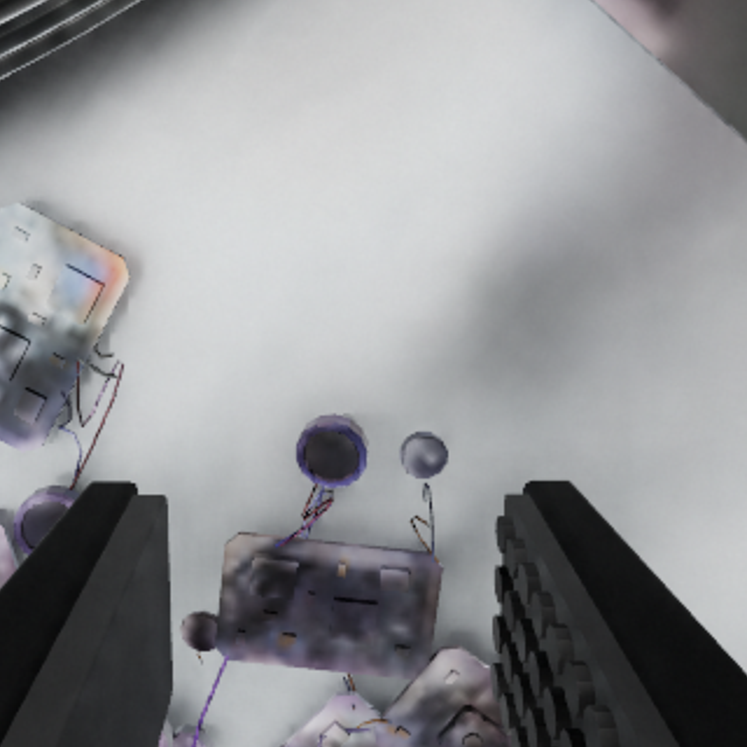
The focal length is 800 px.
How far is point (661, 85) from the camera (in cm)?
8.5
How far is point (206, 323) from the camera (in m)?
0.089
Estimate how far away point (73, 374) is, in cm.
8.7
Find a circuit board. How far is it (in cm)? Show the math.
Position in the image: (318, 587)
Opposite edges: (219, 606), (431, 644)
Apparent size = sqrt((431 - 219)^2 + (644 - 606)^2) = 215 px
Real size ≈ 2.5 cm
Depth = focal length * real size / apparent size = 800 * 2.5 / 215 = 9.3 cm
